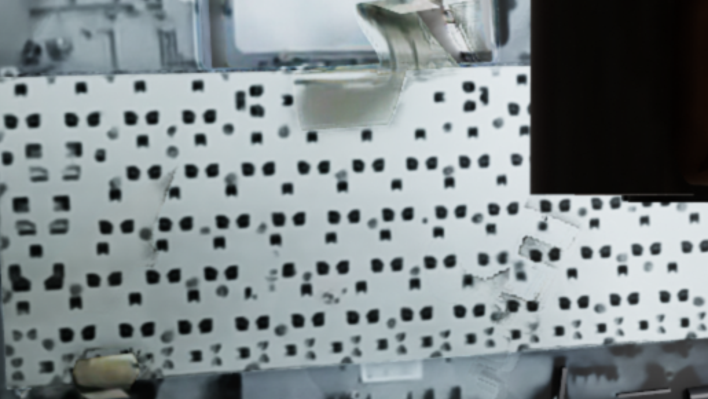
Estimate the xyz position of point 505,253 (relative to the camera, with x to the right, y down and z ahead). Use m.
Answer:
(0.058, 0.021, 0.222)

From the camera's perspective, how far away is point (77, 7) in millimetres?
252

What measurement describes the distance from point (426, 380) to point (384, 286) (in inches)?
1.57

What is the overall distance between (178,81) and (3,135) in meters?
0.062

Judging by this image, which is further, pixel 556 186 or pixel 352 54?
pixel 352 54

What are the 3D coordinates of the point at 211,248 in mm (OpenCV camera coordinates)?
(-49, 18, 235)

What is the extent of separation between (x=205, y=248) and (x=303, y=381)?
61 millimetres

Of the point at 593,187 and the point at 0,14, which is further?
the point at 0,14

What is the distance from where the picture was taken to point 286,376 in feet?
0.762

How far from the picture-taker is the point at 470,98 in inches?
8.98

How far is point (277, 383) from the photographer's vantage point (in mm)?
233

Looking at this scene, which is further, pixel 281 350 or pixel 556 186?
pixel 281 350

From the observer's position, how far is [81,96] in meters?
0.245

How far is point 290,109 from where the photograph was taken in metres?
0.236

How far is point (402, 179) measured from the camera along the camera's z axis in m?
0.229

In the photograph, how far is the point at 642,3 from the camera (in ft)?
0.131

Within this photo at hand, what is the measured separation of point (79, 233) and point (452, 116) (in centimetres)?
14.0
